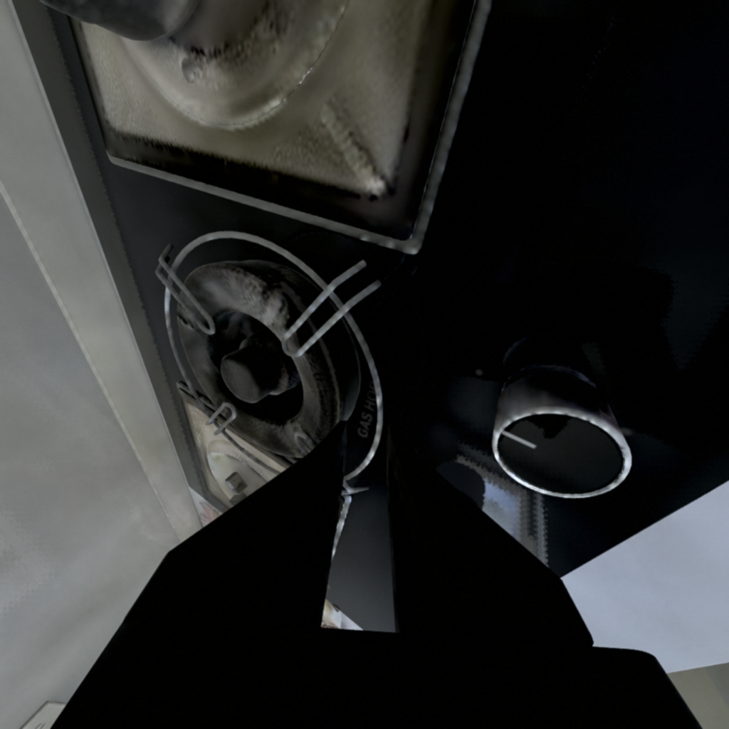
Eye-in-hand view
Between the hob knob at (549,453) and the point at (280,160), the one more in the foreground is the hob knob at (549,453).
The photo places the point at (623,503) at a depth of 115 mm.
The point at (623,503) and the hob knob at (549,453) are 70 mm apart.
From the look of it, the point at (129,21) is 101 mm from the camera.
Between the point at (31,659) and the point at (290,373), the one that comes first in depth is the point at (290,373).
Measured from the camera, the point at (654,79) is 66 mm away.
